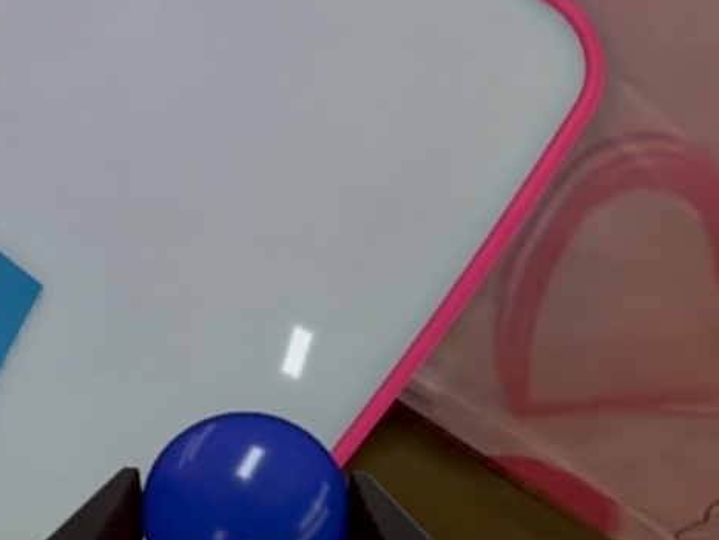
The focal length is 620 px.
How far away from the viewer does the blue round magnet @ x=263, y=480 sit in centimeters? 10.2
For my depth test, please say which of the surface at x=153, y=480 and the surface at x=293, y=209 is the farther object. surface at x=293, y=209
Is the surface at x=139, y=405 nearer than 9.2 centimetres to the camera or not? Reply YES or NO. NO
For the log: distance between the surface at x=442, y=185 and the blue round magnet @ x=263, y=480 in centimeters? 10.0
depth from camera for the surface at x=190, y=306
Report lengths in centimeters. 17.4
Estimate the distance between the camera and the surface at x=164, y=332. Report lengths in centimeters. 17.4
